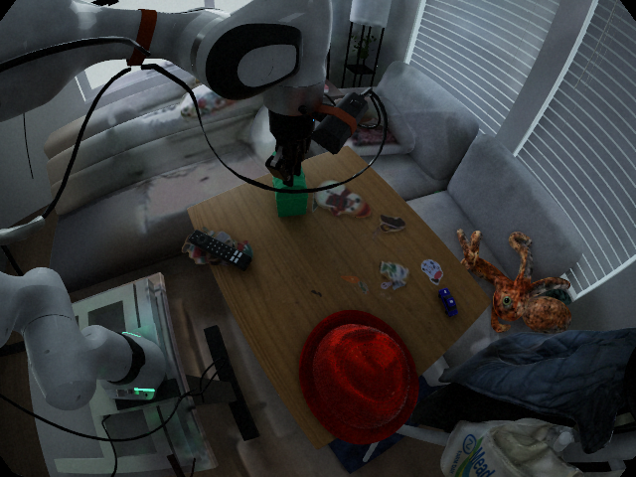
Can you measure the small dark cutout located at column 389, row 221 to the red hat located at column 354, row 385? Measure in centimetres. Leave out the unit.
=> 40.0
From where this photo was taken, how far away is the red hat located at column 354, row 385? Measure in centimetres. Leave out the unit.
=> 33.6
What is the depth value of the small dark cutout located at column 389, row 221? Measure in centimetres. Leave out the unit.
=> 62.4
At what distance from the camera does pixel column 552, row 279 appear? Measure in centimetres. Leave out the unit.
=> 83.7
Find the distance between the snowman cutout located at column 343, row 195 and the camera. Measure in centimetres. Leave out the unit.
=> 65.6
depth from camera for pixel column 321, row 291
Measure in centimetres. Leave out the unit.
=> 51.8
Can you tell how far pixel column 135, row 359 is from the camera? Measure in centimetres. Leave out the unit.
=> 43.0
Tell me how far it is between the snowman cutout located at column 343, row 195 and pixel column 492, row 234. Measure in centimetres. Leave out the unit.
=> 93.9
